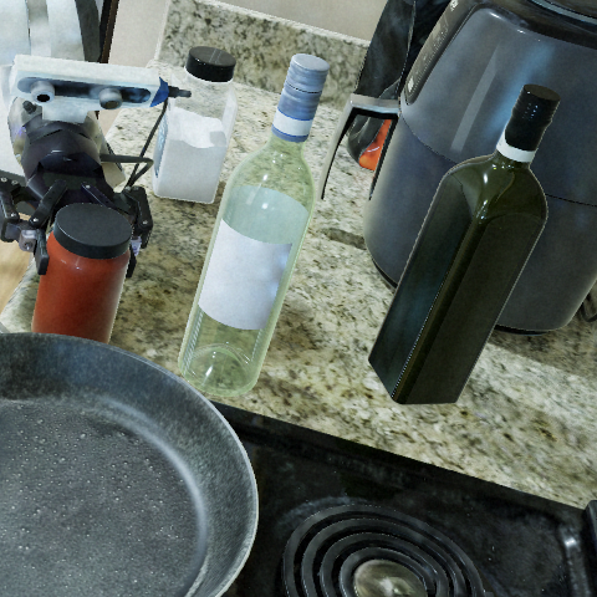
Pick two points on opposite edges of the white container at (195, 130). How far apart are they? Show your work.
Actual size ≈ 14.4 cm
Edge pixels: (180, 200), (207, 80)
Size in the image = √((207 − 180)² + (200 − 80)²) = 123 px
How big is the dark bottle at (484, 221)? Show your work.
Actual size ≈ 28.3 cm
Edge pixels: (408, 405), (528, 116)
Size in the image = √((528 − 408)² + (405 − 116)²) = 313 px
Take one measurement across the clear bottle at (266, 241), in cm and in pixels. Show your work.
Actual size ≈ 7.3 cm
Edge pixels: (215, 224), (299, 253)
Size in the image = √((299 − 215)² + (253 − 224)²) = 89 px
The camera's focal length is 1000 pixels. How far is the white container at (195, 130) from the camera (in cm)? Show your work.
Distance from the camera = focal length × actual size / size in the image = 1000 × 14.4 / 123 = 117.1 cm
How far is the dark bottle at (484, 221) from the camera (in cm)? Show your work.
Distance from the camera = focal length × actual size / size in the image = 1000 × 28.3 / 313 = 90.4 cm
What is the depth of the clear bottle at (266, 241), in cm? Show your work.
Distance from the camera = focal length × actual size / size in the image = 1000 × 7.3 / 89 = 82.0 cm
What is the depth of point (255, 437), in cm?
78.4
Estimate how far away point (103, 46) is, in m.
1.567
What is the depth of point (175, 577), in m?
0.639
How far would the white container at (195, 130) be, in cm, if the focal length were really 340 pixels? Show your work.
Distance from the camera = focal length × actual size / size in the image = 340 × 14.4 / 123 = 39.8 cm
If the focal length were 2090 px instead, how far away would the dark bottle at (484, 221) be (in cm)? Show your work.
Distance from the camera = focal length × actual size / size in the image = 2090 × 28.3 / 313 = 189.0 cm
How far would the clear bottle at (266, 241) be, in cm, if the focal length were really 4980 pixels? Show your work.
Distance from the camera = focal length × actual size / size in the image = 4980 × 7.3 / 89 = 408.5 cm
